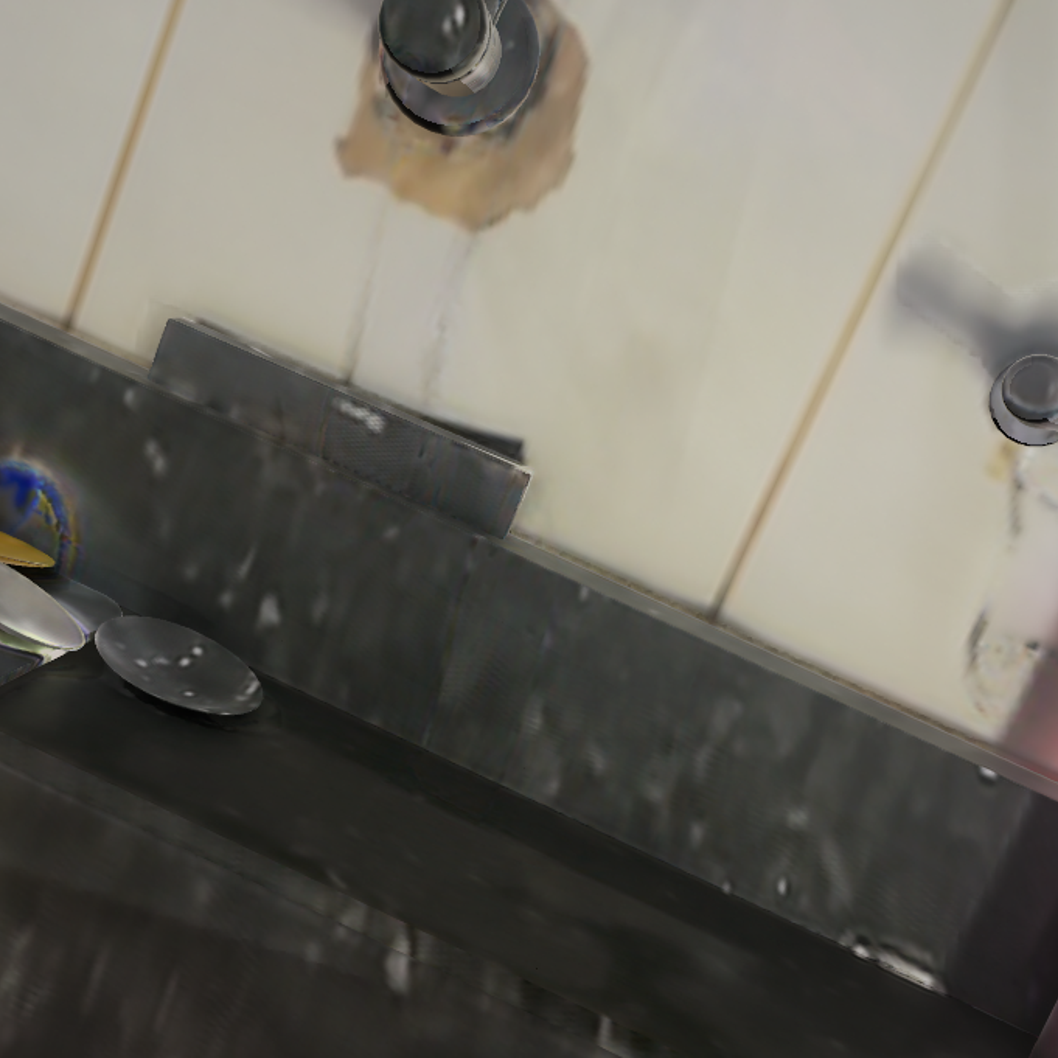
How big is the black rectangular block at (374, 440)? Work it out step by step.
Physical size ≈ 13.4 cm
Edges: (158, 347), (520, 504)
Apparent size = √((520 - 158)² + (504 - 347)²) = 395 px
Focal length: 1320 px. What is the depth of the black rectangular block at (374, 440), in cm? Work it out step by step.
Distance from the camera = focal length × physical size / apparent size = 1320 × 13.4 / 395 = 44.8 cm
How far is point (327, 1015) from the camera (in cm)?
34.5
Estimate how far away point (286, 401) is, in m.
0.442
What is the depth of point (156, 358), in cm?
44.9
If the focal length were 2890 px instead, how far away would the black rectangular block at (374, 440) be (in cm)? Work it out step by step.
Distance from the camera = focal length × physical size / apparent size = 2890 × 13.4 / 395 = 98.0 cm
